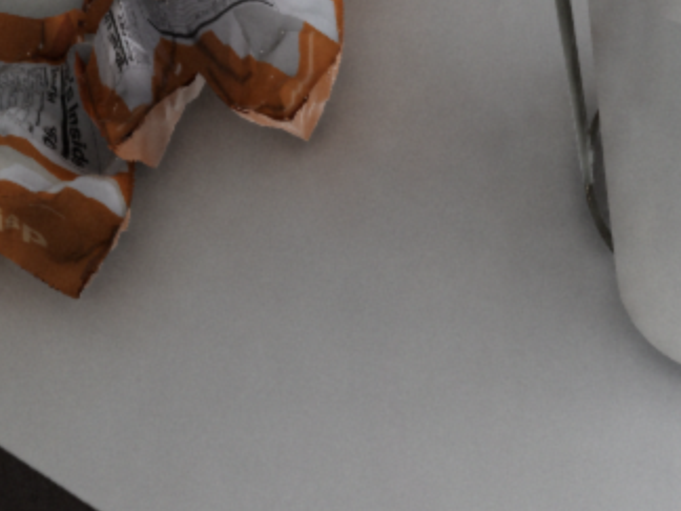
est. distance the orange snack bag at (274, 13) to the spot at pixel (297, 493) ... 7.9 in
measured depth of the orange snack bag at (274, 13) ... 25.7 in
measured depth of the spot at pixel (297, 493) ... 25.0 in
the spot at pixel (211, 436) distance from lens ... 25.6 in
